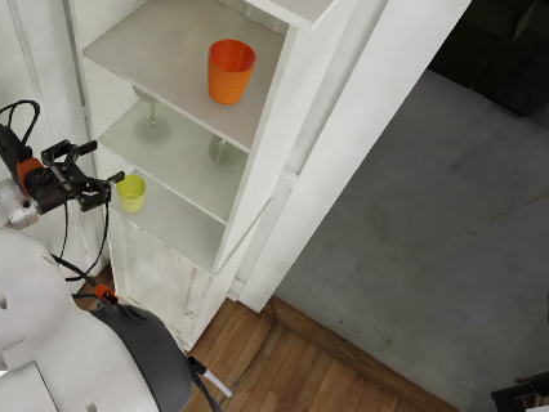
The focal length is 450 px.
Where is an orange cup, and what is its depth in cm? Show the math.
Location: (236, 62)
Edges: (231, 40), (231, 104)
Size in the image = 104 − 40 = 64 px
Actual size ≈ 10.1 cm
Depth = focal length × actual size / size in the image = 450 × 10.1 / 64 = 71.0 cm
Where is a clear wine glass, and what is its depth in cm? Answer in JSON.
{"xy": [160, 131], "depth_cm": 102.3}
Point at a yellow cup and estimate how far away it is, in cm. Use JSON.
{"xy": [133, 191], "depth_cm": 120.9}
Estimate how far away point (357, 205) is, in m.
2.362
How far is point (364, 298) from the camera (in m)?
2.095
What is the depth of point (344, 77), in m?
0.913
